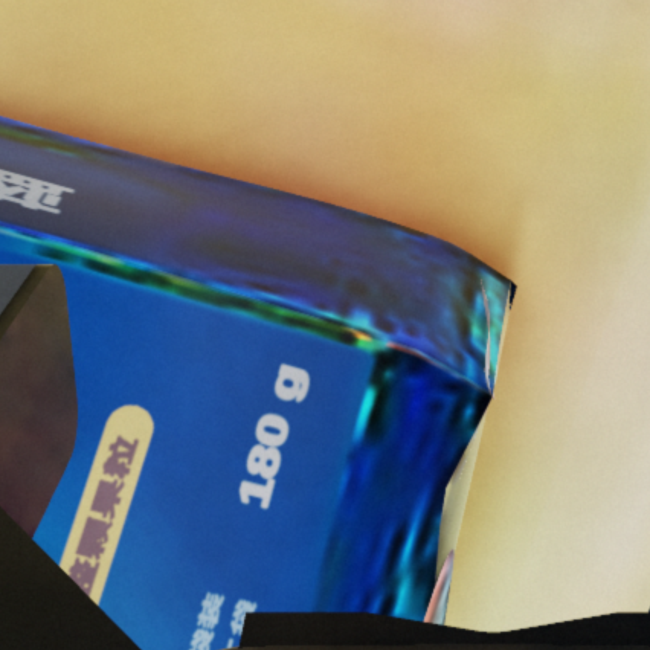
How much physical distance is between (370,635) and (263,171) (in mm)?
191

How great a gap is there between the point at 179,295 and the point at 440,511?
0.203 ft

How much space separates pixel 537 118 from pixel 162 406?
0.09 metres

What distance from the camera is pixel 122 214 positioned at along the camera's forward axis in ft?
0.79

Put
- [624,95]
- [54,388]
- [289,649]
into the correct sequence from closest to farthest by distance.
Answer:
1. [289,649]
2. [54,388]
3. [624,95]

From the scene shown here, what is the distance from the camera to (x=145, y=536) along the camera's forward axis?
0.784 ft

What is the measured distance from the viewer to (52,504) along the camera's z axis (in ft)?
0.78

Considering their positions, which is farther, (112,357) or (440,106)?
(440,106)

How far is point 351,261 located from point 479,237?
1.30 inches

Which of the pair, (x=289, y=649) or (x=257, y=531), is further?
(x=257, y=531)

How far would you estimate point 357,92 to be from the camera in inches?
10.33

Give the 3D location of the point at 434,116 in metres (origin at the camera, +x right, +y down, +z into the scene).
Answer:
(0.021, -0.041, 0.262)

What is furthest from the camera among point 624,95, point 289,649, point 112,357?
point 624,95

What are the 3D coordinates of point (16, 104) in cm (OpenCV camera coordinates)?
(-6.0, -4.3, 26.9)

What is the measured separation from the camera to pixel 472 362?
0.784ft

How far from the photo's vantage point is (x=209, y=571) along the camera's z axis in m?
0.24

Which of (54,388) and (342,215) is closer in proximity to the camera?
(54,388)

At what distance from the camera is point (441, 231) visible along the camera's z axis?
26.9cm

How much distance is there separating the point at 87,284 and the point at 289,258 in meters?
0.04

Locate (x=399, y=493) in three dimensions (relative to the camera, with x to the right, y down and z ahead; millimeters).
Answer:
(13, 29, 239)

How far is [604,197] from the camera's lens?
264 millimetres

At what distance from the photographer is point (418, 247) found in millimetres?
262

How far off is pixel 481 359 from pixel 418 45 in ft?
0.21
